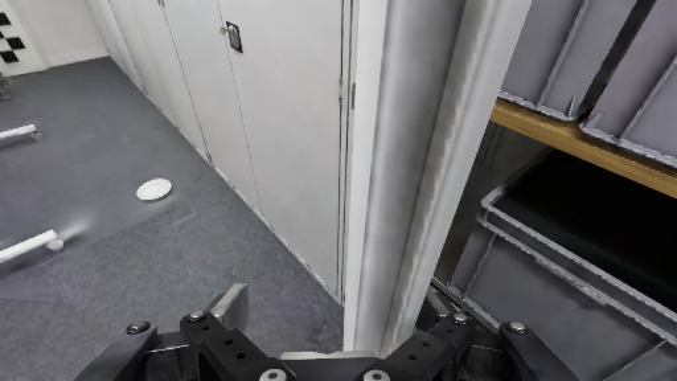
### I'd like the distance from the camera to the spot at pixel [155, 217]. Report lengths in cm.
Around 181.9 centimeters.

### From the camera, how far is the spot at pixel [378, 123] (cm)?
Around 10.5 centimeters.

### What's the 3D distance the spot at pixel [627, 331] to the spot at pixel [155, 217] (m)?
Around 1.984 meters.

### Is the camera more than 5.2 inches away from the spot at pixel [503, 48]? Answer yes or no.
No.

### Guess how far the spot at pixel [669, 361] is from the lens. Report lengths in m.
Around 0.529 meters.

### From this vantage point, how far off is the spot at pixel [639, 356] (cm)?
Around 54.9 centimeters.

